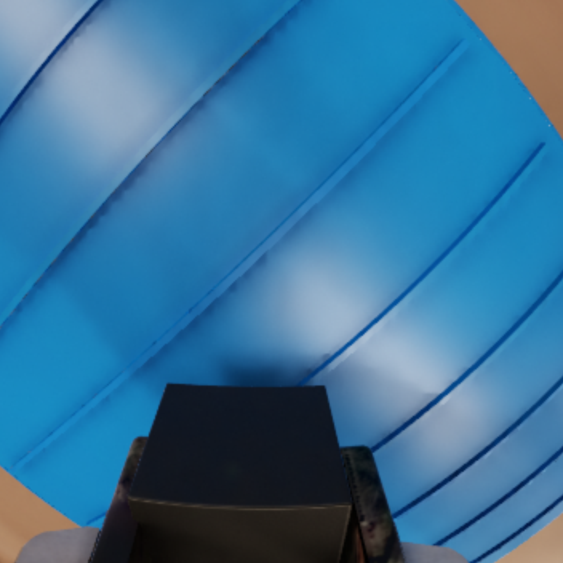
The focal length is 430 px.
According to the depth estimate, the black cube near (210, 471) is 7.0 cm from the camera.
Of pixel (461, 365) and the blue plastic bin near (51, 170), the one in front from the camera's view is the blue plastic bin near (51, 170).
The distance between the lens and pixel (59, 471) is 13.1 cm.
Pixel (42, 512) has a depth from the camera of 36.0 cm.
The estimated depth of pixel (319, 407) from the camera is 8.8 cm.
